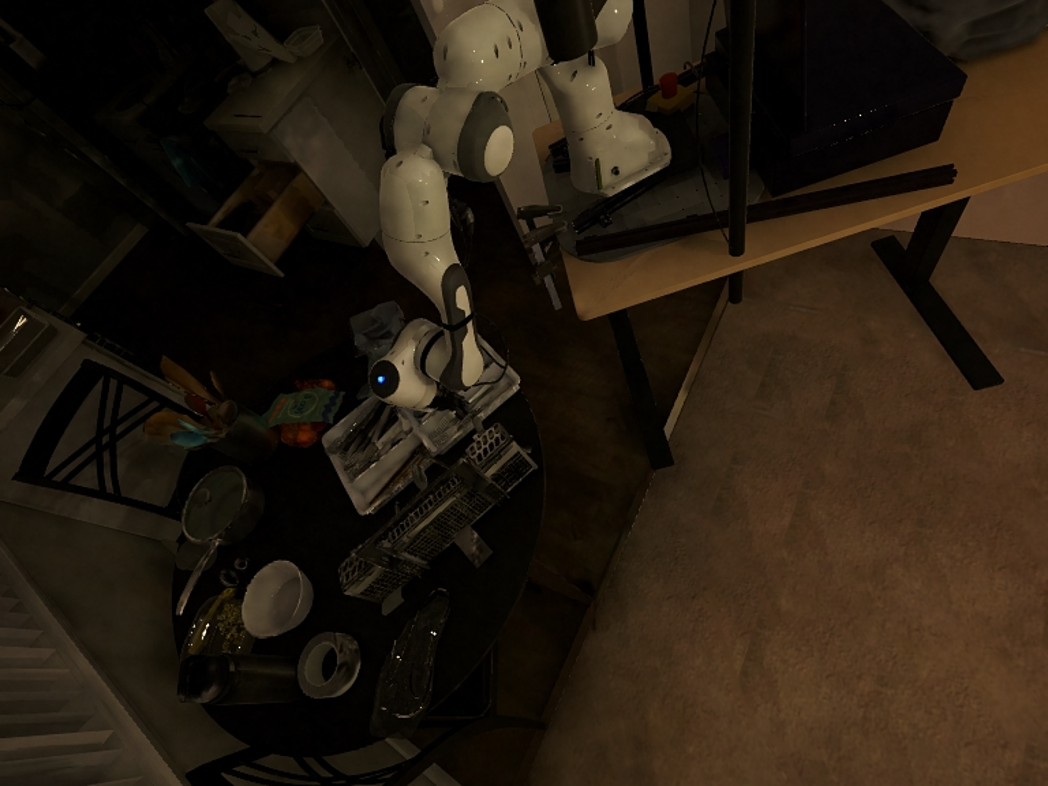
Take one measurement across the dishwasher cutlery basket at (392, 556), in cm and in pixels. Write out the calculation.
Real size ≈ 45.1 cm
Opposite edges: (353, 596), (517, 442)
Size in pixels = √((517 − 353)² + (596 − 442)²) = 225 px
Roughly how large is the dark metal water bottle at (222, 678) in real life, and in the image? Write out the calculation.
Real size ≈ 23.9 cm
Opposite edges: (179, 678), (297, 678)
Size in pixels = 297 − 179 = 118 px
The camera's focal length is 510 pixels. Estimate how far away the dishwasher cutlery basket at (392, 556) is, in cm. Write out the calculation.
Distance from the camera = focal length × real size ÷ size in pixels = 510 × 45.1 ÷ 225 = 102.2 cm
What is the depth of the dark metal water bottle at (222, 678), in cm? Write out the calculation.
Distance from the camera = focal length × real size ÷ size in pixels = 510 × 23.9 ÷ 118 = 103.3 cm
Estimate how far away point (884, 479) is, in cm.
156.0
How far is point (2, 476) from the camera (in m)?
1.82
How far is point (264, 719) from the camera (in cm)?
109.1
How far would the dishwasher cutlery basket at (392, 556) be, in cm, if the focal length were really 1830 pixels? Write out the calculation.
Distance from the camera = focal length × real size ÷ size in pixels = 1830 × 45.1 ÷ 225 = 366.8 cm
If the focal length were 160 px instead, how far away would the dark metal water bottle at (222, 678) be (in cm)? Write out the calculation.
Distance from the camera = focal length × real size ÷ size in pixels = 160 × 23.9 ÷ 118 = 32.4 cm
